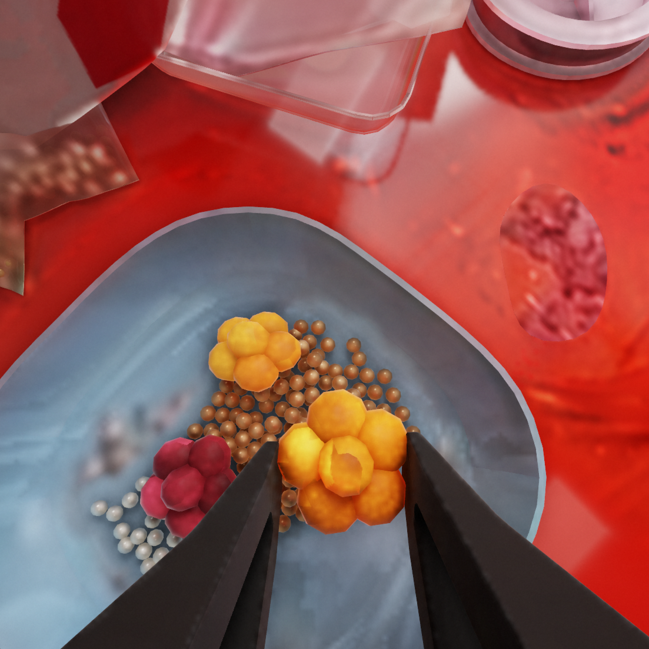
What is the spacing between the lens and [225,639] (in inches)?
2.78

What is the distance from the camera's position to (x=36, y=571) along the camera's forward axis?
0.109 metres

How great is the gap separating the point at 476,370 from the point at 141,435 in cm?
10.3

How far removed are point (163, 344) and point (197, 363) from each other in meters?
0.013

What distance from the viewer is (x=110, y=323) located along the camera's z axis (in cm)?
12.0

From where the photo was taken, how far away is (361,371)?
4.89 inches

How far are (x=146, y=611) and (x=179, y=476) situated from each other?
64mm

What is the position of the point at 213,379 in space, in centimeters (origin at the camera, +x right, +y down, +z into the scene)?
(-3.5, 1.8, 12.9)

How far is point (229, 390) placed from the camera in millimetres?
124

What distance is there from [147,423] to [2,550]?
4.5 cm

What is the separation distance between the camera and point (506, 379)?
10.2cm

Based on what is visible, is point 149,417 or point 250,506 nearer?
point 250,506

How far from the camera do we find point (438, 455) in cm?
7.6

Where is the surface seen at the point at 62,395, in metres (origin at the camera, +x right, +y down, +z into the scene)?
(-0.077, 0.021, 0.120)

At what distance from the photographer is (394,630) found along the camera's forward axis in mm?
108

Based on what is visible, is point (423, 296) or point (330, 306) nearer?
point (423, 296)

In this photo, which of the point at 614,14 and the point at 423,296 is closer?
the point at 423,296
